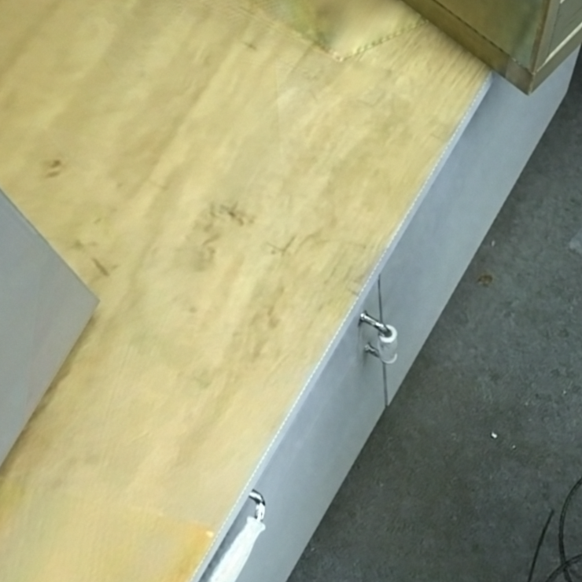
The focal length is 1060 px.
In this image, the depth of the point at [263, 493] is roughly 41 in.
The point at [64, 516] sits 32 in from the camera.
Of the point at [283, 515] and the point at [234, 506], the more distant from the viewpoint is the point at [283, 515].
